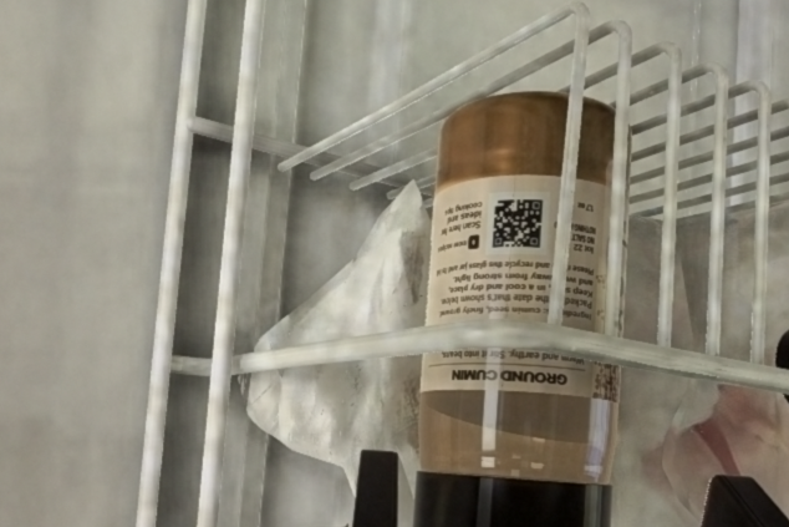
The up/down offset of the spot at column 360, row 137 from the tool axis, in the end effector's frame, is 6 centimetres up.
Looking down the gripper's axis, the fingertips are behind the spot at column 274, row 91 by 11 centimetres.
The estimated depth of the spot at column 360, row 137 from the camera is 28 centimetres.
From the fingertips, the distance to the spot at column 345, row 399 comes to 7 centimetres.
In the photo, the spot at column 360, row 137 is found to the left of the gripper.
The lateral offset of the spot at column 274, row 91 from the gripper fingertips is 6 centimetres left.
